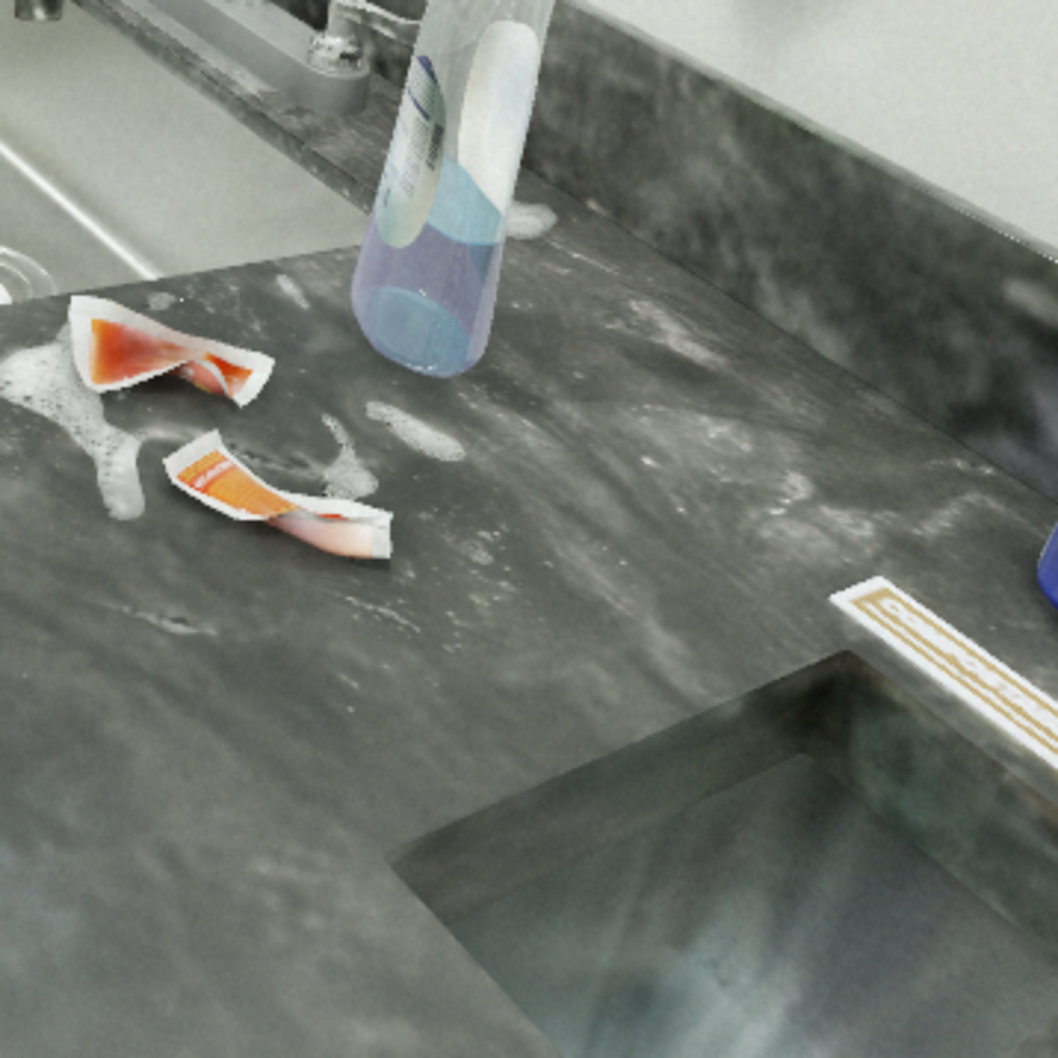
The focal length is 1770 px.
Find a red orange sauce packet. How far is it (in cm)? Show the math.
Pixel: (107, 362)
Edges: (70, 334), (253, 398)
Size in the image = √((253 - 70)² + (398 - 334)²) = 194 px
Physical size ≈ 8.0 cm
Depth = focal length · physical size / size in the image = 1770 · 8.0 / 194 = 73.0 cm
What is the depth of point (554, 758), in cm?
58.0
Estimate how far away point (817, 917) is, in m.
0.83
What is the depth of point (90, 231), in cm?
116.3
